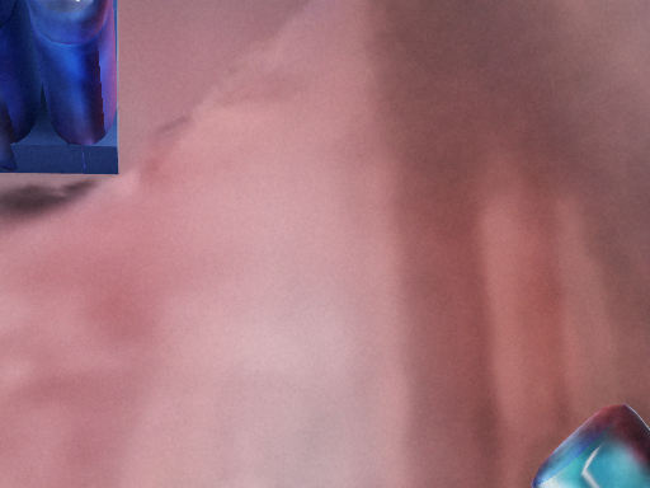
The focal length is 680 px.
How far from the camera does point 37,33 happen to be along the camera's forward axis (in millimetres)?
139

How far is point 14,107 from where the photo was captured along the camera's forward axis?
0.16 metres

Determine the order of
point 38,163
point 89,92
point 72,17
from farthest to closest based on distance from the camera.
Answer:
point 38,163 → point 89,92 → point 72,17

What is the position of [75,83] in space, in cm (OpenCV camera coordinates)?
(-5.4, -3.5, 14.9)

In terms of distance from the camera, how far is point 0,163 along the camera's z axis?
173 millimetres

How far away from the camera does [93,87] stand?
15.3 cm

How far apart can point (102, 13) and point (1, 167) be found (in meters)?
0.06

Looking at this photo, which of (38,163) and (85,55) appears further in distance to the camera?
(38,163)

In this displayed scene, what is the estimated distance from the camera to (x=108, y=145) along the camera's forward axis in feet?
0.56

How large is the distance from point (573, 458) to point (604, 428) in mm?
12

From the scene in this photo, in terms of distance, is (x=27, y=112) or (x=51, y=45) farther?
(x=27, y=112)

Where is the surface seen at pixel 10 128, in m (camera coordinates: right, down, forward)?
(-0.074, -0.027, 0.161)

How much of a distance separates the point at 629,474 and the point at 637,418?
0.054ft

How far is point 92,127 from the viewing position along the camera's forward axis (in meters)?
0.17

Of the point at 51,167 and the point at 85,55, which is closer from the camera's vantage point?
the point at 85,55

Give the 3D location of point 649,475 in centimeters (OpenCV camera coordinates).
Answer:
(7.9, 5.6, 16.6)

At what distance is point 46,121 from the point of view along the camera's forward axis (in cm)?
17.1

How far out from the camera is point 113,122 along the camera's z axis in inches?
6.90

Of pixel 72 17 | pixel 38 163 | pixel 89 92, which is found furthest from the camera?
pixel 38 163

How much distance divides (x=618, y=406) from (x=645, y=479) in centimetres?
1.9

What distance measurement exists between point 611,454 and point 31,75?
0.542 ft

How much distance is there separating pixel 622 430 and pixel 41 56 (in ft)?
0.53

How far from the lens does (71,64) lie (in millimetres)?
143
